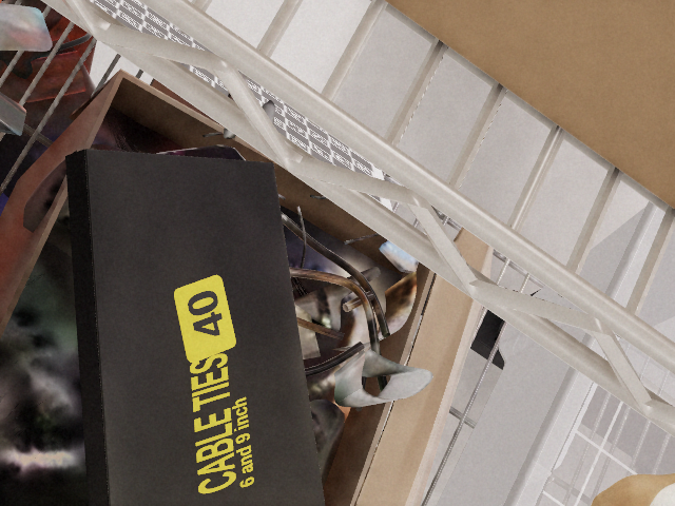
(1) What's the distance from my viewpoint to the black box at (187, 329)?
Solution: 1.071 meters, roughly.
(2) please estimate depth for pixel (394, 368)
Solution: 1.167 meters or so.
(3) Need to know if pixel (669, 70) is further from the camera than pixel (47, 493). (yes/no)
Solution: No
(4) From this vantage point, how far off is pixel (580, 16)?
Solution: Maybe 0.481 meters.
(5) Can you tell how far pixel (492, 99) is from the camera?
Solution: I'd say 0.518 meters.
